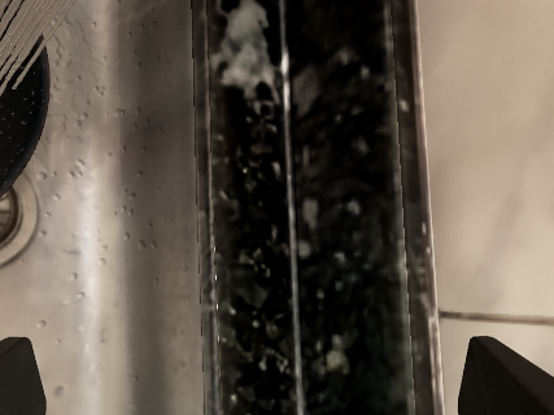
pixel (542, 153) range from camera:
33.0 centimeters
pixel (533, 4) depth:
33.6 centimeters
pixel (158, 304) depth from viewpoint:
47.5 centimeters
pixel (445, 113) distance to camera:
38.2 centimeters
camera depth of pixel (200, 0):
44.7 centimeters
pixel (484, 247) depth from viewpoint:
35.7 centimeters
